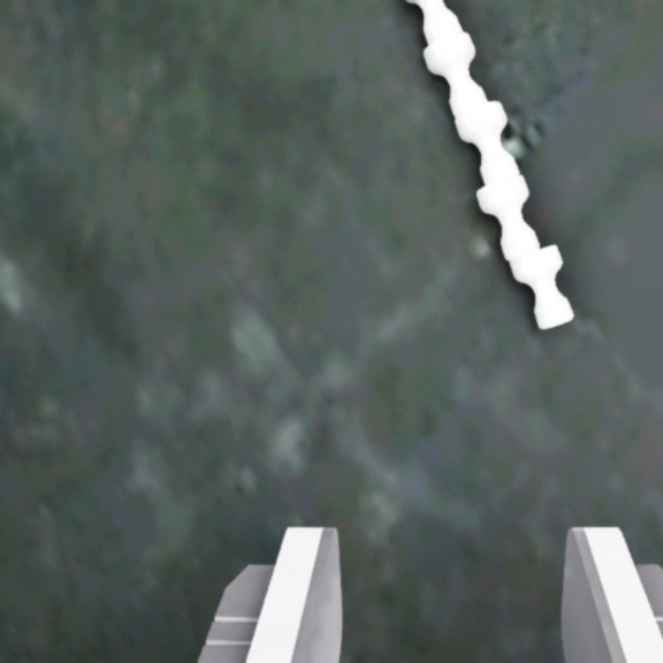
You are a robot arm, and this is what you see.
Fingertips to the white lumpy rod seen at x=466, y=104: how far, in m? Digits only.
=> 0.100
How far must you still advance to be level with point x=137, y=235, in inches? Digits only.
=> 3.0
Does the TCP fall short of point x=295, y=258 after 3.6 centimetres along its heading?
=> yes
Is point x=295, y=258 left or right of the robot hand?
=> left
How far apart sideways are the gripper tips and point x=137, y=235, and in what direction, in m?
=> left by 0.066
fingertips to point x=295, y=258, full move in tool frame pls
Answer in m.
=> left by 0.032, up by 0.029 and forward by 0.074
